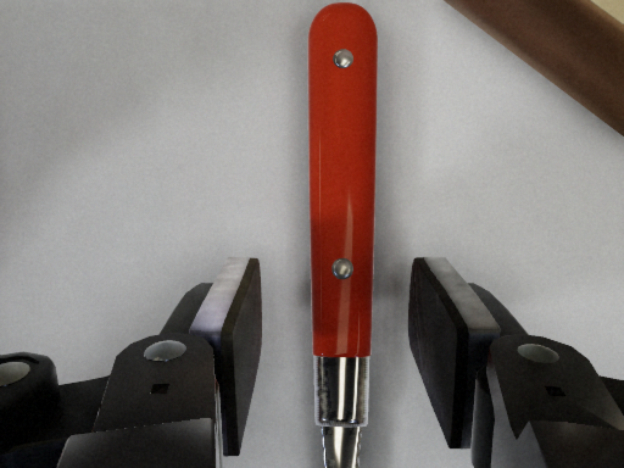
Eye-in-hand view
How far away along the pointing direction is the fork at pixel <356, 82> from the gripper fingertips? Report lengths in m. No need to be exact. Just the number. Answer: 0.02
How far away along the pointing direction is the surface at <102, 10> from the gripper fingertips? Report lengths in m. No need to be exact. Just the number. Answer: 0.04
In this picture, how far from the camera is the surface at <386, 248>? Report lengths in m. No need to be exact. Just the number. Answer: 0.13
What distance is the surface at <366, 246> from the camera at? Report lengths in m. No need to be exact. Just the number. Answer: 0.11
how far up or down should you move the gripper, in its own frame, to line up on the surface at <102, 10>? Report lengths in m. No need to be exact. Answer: up: 0.06
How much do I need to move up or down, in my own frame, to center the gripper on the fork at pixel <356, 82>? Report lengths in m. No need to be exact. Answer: up: 0.05
